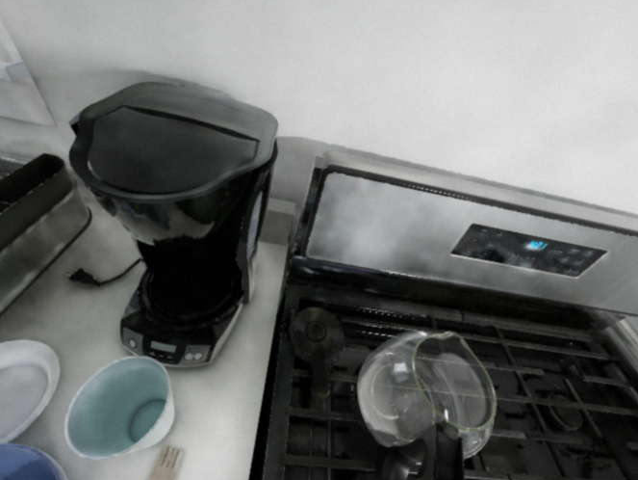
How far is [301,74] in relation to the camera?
0.377m

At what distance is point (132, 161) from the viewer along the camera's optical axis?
0.230 m

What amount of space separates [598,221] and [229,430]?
2.117ft

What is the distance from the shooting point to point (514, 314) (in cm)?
60.3

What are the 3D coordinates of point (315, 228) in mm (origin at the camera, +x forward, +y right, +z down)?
(405, -8, -19)

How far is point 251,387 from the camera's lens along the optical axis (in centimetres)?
39.4

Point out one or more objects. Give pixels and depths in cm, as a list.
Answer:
- teal cup (122, 391): 29.9 cm
- stove grate (283, 379): 38.3 cm
- black coffee maker (198, 193): 22.0 cm
- glass coffee carafe (420, 422): 28.4 cm

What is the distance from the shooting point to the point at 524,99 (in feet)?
1.306

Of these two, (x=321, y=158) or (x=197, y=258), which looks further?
(x=197, y=258)

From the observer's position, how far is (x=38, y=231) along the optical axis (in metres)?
0.362

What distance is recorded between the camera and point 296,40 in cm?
34.6

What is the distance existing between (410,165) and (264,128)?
0.294 m

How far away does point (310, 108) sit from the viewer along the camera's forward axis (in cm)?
41.2

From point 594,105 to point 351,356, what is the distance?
1.861ft

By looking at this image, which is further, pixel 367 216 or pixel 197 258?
pixel 197 258

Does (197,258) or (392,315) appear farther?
(392,315)

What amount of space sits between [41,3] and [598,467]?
1.140m

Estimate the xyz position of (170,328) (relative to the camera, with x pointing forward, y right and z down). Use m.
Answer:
(0.371, -0.225, 0.132)
